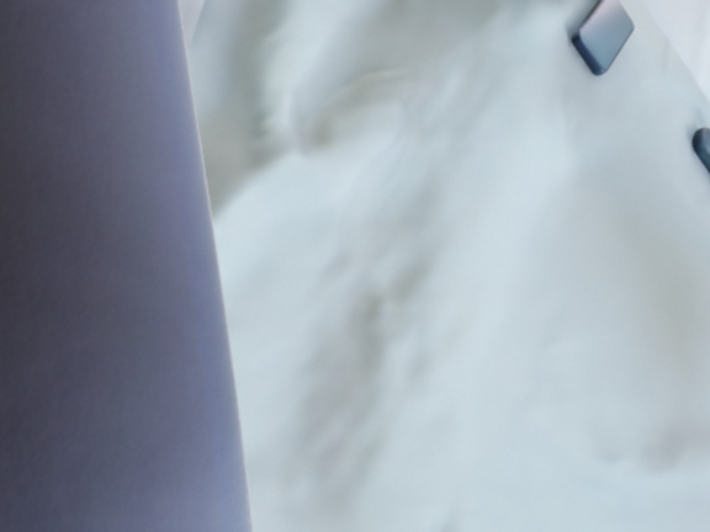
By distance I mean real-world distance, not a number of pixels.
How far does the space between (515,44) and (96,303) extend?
578 mm

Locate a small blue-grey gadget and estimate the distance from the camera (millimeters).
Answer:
(603,40), 656 millimeters

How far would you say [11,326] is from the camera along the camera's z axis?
64 millimetres

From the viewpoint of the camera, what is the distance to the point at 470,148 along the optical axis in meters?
0.507

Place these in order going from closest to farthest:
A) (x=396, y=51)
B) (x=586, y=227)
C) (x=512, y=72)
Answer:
(x=396, y=51), (x=512, y=72), (x=586, y=227)

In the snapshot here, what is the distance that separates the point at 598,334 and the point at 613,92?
27.4 centimetres

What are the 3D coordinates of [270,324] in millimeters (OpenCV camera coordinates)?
(-54, 38, 386)

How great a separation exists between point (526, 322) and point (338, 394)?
0.199 meters

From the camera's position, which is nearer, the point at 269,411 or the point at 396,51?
the point at 269,411

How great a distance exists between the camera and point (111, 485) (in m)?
0.068

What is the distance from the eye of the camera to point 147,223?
0.077 metres

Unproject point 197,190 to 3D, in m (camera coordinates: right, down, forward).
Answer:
(-0.023, -0.011, 0.087)

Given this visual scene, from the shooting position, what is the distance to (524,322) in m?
0.514

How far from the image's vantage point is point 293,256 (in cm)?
39.9

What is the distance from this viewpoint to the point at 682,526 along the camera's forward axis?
588 mm

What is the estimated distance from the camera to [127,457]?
0.069m

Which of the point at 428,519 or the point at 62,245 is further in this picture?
the point at 428,519

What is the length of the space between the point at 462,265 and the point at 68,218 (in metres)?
0.424
